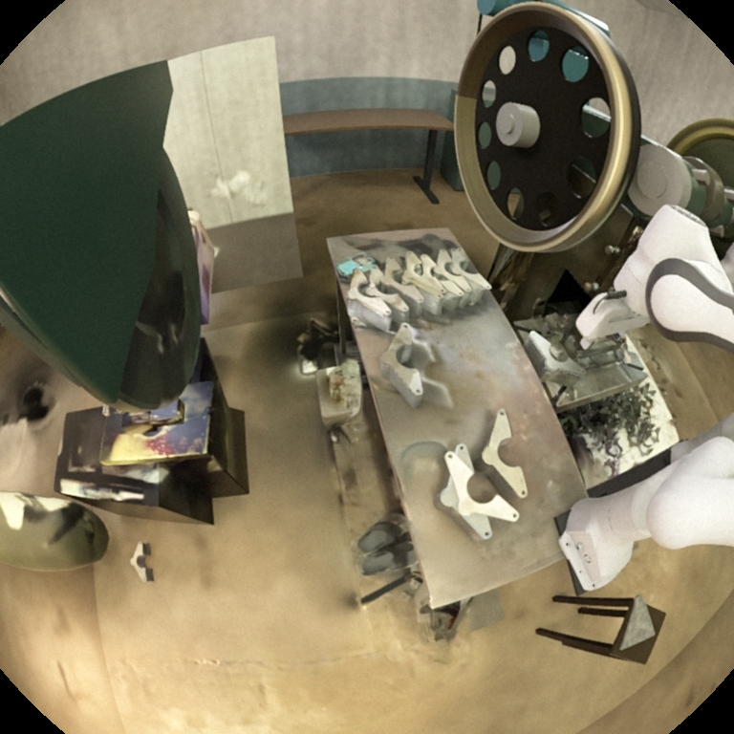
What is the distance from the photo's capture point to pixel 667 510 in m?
0.27

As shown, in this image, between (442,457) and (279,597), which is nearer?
(442,457)

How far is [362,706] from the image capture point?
33.28 inches

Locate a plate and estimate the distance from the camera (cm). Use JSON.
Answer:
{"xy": [510, 473], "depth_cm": 59.4}

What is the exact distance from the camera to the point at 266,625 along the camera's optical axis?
41.29 inches

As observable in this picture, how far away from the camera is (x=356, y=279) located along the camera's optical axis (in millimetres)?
899

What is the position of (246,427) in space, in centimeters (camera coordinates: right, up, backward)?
(-61.3, -30.8, -156.5)

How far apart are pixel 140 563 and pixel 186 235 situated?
1.47 meters

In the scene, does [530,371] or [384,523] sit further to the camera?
[384,523]

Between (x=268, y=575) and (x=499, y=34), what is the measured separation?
206.2 cm

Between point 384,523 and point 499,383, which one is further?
point 384,523

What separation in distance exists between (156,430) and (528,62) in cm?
150.0

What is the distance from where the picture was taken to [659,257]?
30.6 centimetres

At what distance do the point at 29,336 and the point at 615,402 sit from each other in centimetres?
263.8

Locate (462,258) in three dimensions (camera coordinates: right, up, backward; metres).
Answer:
(0.303, 0.346, -0.975)

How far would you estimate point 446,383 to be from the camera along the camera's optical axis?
2.601 ft

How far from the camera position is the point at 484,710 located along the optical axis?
80.0cm

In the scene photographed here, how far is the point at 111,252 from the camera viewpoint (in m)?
0.34
